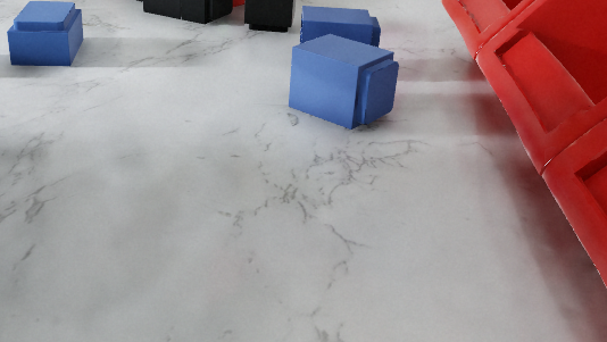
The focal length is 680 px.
Along the camera's viewing axis, the blue toy brick seen at (318, 68) is 31.9 centimetres out.
A string stretched from the blue toy brick seen at (318, 68) to the surface at (522, 269) would measure 13.7 centimetres.
Out of the surface at (522, 269) and the black small toy brick seen at (265, 8), the one further from the camera is the black small toy brick seen at (265, 8).
